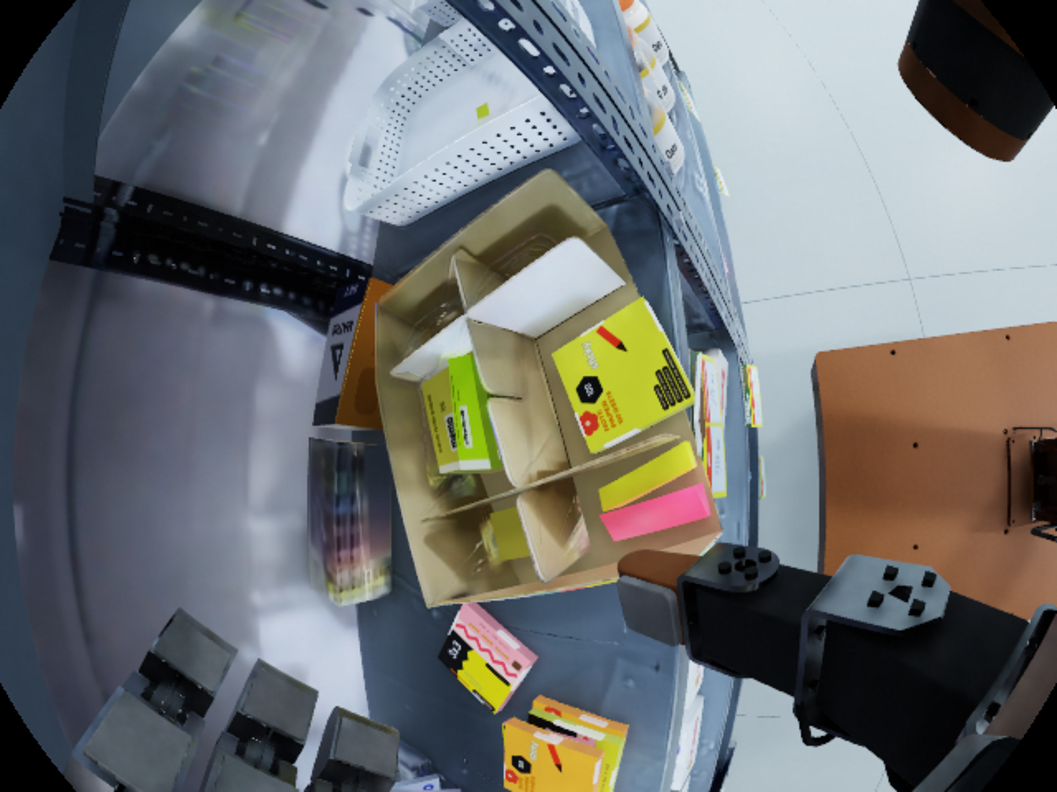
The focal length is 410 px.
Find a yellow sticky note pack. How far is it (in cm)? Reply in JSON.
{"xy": [603, 378], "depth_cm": 27.3}
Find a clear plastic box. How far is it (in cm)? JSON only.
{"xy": [349, 484], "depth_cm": 36.1}
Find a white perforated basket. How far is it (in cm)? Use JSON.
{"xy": [473, 91], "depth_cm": 43.5}
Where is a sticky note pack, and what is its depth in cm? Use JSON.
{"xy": [466, 650], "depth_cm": 31.1}
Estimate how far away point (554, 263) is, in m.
0.246
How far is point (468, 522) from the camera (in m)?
0.294
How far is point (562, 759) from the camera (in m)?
0.213
